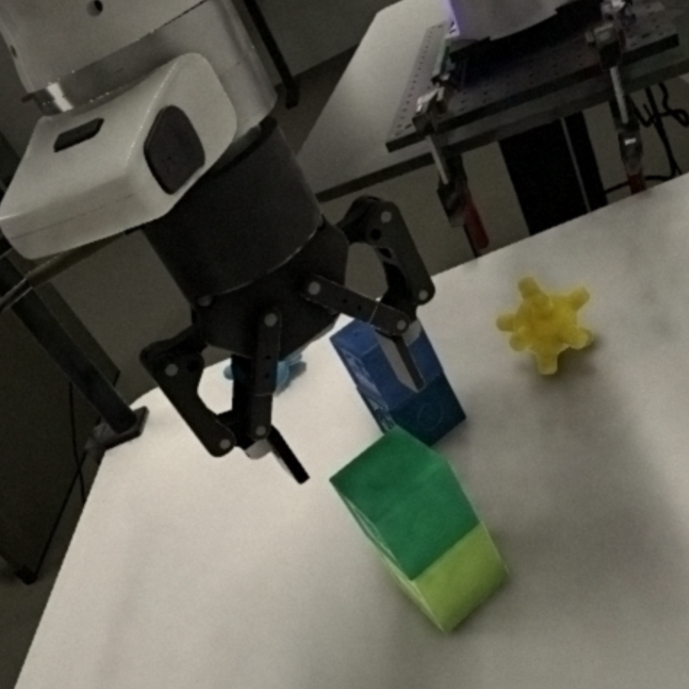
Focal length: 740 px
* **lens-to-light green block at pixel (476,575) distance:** 44.3 cm
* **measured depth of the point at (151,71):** 26.2 cm
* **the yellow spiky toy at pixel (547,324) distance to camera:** 56.8 cm
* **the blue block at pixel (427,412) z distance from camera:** 57.4 cm
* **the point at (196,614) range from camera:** 55.1 cm
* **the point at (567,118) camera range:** 148.1 cm
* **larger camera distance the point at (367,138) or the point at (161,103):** The point at (367,138)
